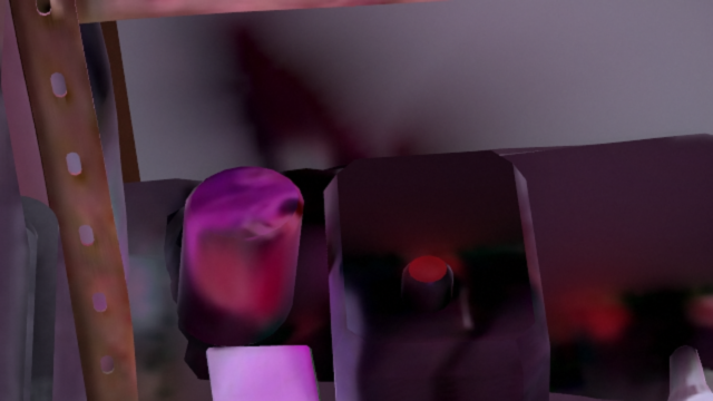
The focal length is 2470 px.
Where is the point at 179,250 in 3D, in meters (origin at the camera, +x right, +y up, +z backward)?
(-0.122, -0.034, -1.704)

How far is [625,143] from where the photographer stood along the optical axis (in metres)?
1.732

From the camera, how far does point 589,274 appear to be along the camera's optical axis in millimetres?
1663

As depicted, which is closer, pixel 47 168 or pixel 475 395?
pixel 47 168

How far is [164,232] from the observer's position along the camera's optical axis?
1747mm

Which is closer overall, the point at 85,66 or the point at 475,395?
the point at 85,66

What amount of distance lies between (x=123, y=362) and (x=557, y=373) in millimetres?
339

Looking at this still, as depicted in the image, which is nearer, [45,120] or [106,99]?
[45,120]

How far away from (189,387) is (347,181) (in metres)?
0.173

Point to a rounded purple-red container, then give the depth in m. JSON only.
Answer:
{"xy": [262, 231], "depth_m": 1.603}

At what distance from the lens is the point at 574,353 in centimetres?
163.2

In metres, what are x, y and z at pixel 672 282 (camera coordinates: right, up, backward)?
(0.212, -0.055, -1.658)

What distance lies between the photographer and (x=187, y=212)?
162.3cm

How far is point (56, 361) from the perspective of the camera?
0.715 m

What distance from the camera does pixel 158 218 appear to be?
175.8cm

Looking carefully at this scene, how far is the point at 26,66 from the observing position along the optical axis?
1264 millimetres

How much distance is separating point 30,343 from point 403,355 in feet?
2.602

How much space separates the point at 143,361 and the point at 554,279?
282mm
